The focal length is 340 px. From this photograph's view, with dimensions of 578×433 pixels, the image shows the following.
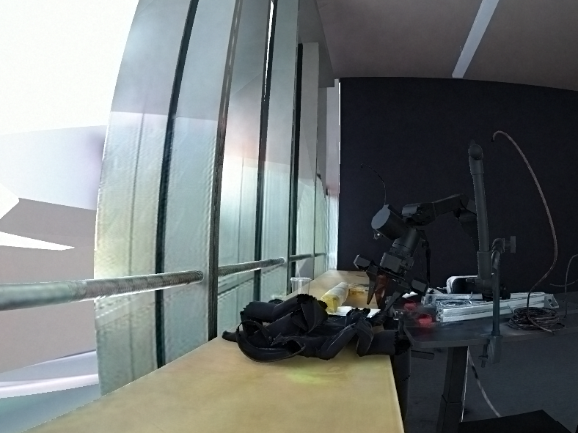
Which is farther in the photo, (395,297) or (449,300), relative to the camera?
(449,300)

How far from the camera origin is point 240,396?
0.514m

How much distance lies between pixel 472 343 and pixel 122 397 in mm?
736

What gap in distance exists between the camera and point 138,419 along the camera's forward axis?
38.8 centimetres

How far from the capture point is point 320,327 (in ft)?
3.187

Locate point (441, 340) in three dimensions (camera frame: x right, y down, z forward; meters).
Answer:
(0.354, 0.295, 0.707)

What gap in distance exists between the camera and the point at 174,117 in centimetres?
104.6

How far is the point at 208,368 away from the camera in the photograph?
24.88 inches

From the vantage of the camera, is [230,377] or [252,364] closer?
[230,377]

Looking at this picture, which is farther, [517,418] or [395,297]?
[517,418]

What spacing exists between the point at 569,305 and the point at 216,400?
1.109 meters

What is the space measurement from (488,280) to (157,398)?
0.578 meters

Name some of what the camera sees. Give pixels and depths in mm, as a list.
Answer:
- black garment (301, 312): 820 mm

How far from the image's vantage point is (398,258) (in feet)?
2.288

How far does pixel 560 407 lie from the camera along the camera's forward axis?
4.262 feet

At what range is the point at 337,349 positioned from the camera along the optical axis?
70.5 centimetres

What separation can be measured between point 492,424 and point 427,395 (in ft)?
2.720

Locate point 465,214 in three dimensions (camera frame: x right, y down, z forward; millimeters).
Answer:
(520, -2, 909)
